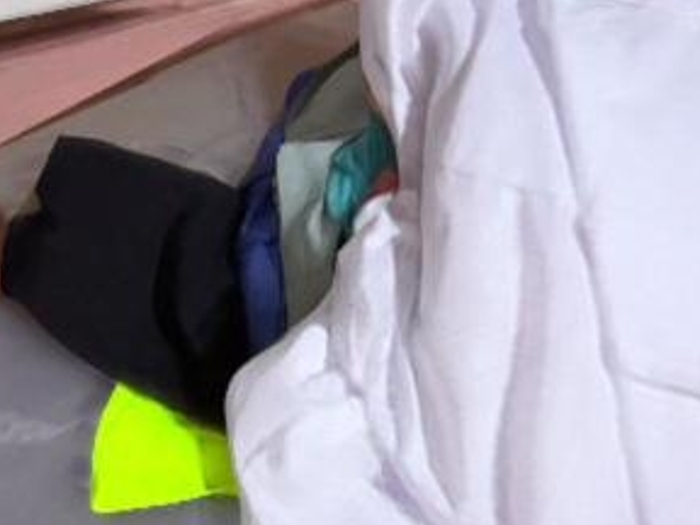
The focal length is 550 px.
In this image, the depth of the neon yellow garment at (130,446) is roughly 32.4 centimeters.
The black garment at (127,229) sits 38.3 centimeters from the camera.
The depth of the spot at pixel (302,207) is 32.8 centimeters.
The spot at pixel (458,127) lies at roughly 22.7 centimeters from the camera.
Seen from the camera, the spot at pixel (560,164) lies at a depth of 21.3 centimeters.
